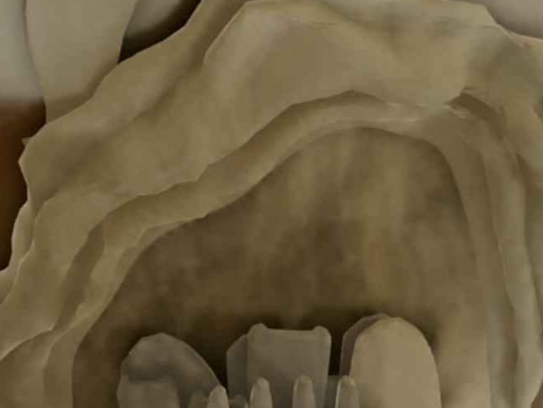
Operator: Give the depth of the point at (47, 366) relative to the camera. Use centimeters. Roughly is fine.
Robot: 11 centimeters
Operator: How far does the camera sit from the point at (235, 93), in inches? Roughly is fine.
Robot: 3 inches
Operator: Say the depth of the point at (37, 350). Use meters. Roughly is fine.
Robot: 0.10 meters
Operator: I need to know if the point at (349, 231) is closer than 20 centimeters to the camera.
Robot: yes
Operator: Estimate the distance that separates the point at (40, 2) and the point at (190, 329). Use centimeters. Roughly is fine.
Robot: 5 centimeters
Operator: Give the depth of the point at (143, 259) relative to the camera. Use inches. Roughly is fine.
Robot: 4 inches
